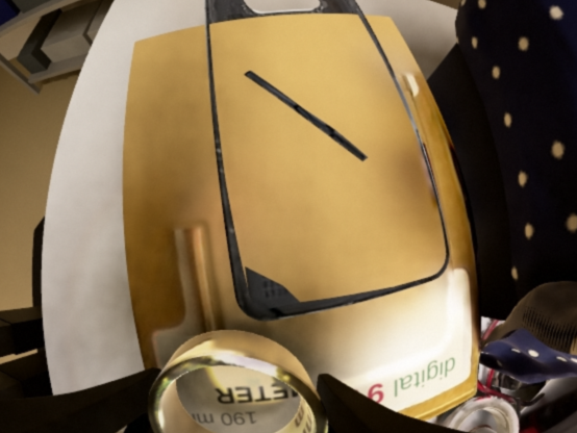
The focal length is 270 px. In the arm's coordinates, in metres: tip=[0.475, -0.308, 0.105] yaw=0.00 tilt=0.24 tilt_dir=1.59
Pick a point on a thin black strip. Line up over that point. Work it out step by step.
Thin black strip: pixel (352, 149)
Going straight down, the gripper lands at: (242, 374)
Offset right in the picture ≈ 0.039 m
Offset up in the picture ≈ 0.078 m
Picture right, in the arm's axes = (cos(yaw), sin(yaw)) = (cos(0.00), sin(0.00)) = (1.000, 0.000)
Picture up, in the arm's axes = (-sin(yaw), cos(yaw)) = (0.000, 1.000)
Move = offset right · picture right + offset up · picture up = 0.039 · (1.000, 0.000) + 0.078 · (0.000, 1.000) = (0.039, 0.078) m
New position = tip + move = (0.475, -0.308) + (0.039, 0.078) = (0.514, -0.230) m
Distance to move = √(0.039² + 0.078²) = 0.087 m
Lined up before moving (within 0.02 m)? 0.087 ≥ 0.02, so no
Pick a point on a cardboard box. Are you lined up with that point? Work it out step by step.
Cardboard box: pixel (168, 137)
Going straight down, the gripper lands at: (242, 374)
Offset right in the picture ≈ -0.028 m
Offset up in the picture ≈ 0.083 m
Picture right, in the arm's axes = (cos(yaw), sin(yaw)) = (cos(0.00), sin(0.00)) = (1.000, 0.000)
Picture up, in the arm's axes = (-sin(yaw), cos(yaw)) = (0.000, 1.000)
Move = offset right · picture right + offset up · picture up = -0.028 · (1.000, 0.000) + 0.083 · (0.000, 1.000) = (-0.028, 0.083) m
New position = tip + move = (0.475, -0.308) + (-0.028, 0.083) = (0.447, -0.225) m
Distance to move = √((-0.028)² + 0.083²) = 0.088 m
Lined up (within 0.02 m)? 0.088 ≥ 0.02, so no
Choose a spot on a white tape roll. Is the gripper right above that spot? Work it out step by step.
White tape roll: pixel (492, 406)
Going straight down, the gripper lands at: (242, 374)
Offset right in the picture ≈ 0.160 m
Offset up in the picture ≈ -0.072 m
Picture right, in the arm's axes = (cos(yaw), sin(yaw)) = (cos(0.00), sin(0.00)) = (1.000, 0.000)
Picture up, in the arm's axes = (-sin(yaw), cos(yaw)) = (0.000, 1.000)
Move = offset right · picture right + offset up · picture up = 0.160 · (1.000, 0.000) + (-0.072) · (0.000, 1.000) = (0.160, -0.072) m
New position = tip + move = (0.475, -0.308) + (0.160, -0.072) = (0.635, -0.380) m
Distance to move = √(0.160² + (-0.072)²) = 0.175 m
Lined up (within 0.02 m)? 0.175 ≥ 0.02, so no
